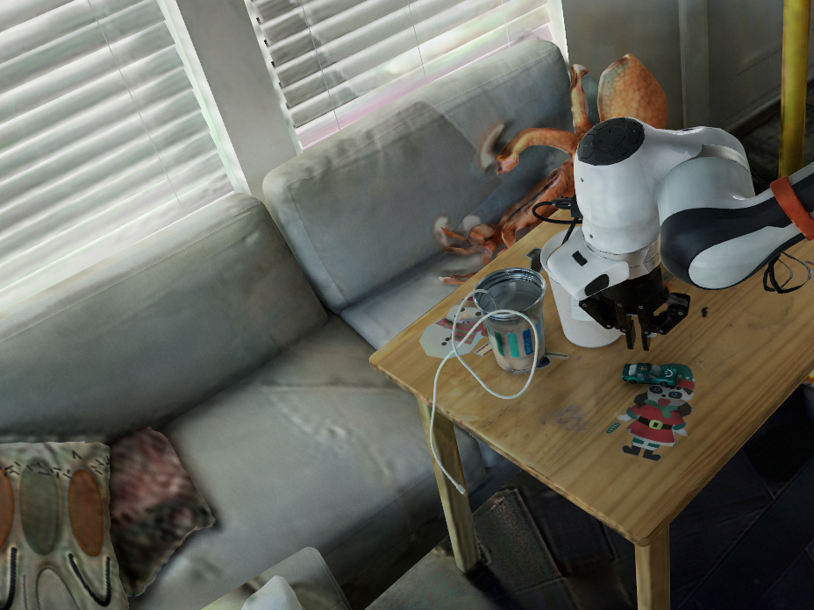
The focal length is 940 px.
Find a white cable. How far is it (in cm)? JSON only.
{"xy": [508, 397], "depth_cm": 121.3}
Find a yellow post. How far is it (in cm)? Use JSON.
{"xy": [790, 53], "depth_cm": 245.9}
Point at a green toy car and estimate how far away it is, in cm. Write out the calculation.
Position in the image: (668, 374)
Edges: (622, 372), (677, 376)
Size in the image = √((677 − 622)² + (376 − 372)²) = 55 px
Physical size ≈ 7.0 cm
Distance from the camera = focal length × physical size / size in the image = 940 × 7.0 / 55 = 119.6 cm
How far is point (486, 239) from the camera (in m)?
2.36
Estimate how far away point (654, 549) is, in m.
1.16
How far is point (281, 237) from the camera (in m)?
2.19
